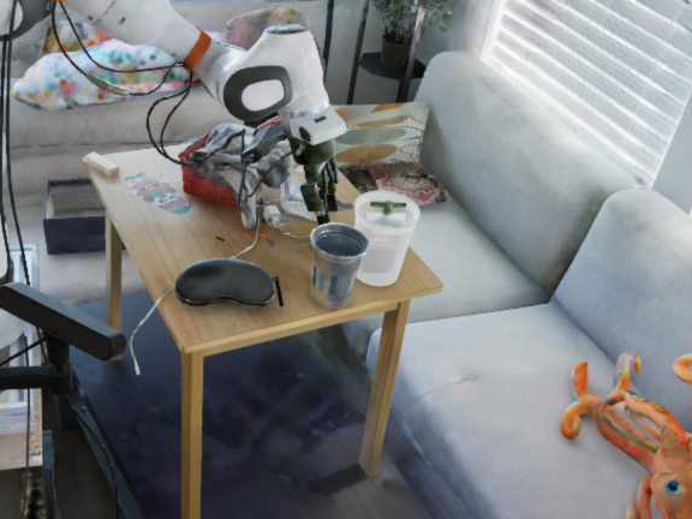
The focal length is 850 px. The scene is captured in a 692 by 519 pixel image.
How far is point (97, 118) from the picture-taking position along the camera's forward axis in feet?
8.696

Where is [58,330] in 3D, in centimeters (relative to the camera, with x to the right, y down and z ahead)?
(-33.5, 8.3, 97.9)

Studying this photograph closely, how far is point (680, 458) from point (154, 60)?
1.852 metres

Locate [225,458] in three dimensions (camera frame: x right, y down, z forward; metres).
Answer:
(-0.262, 0.432, 1.838)

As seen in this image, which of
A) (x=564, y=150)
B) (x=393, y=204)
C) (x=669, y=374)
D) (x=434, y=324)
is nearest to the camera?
(x=393, y=204)

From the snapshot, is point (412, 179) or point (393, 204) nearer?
point (393, 204)

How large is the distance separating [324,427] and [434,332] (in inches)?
18.10

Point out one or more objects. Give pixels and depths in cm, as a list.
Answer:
- black glasses case (233, 282): 138.7 cm
- metallic tumbler (342, 252): 146.7 cm

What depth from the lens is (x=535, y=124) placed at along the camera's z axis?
8.469ft

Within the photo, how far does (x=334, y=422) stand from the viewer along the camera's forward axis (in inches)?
77.47

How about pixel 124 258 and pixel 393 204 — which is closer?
pixel 393 204

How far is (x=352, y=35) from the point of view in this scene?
3.349 metres

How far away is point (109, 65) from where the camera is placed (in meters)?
2.597

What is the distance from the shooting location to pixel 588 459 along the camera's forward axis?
197.6 centimetres

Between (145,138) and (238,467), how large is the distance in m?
1.271

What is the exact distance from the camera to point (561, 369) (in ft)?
7.263

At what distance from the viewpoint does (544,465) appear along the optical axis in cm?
194.2

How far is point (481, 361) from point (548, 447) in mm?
296
